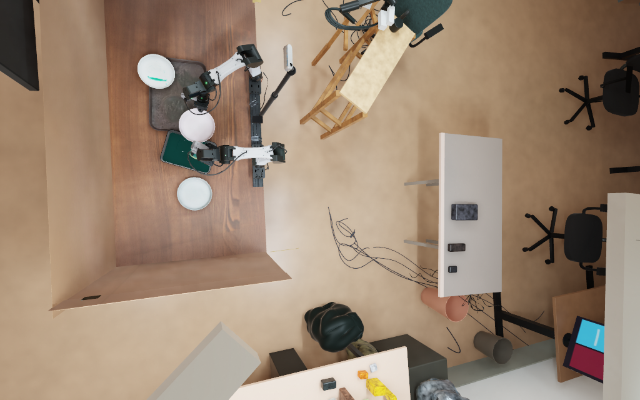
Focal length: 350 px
Looking at the white plate located at x=190, y=200 and pixel x=375, y=43, the camera sits closer to the white plate located at x=190, y=200.
Looking at pixel x=89, y=160 and pixel x=265, y=203, the camera sits closer to pixel x=89, y=160.
Looking at pixel x=280, y=354 and pixel x=210, y=250, the camera sits closer to pixel x=210, y=250.
Looking at pixel x=275, y=20 and pixel x=208, y=214, the camera sits closer to pixel x=208, y=214.
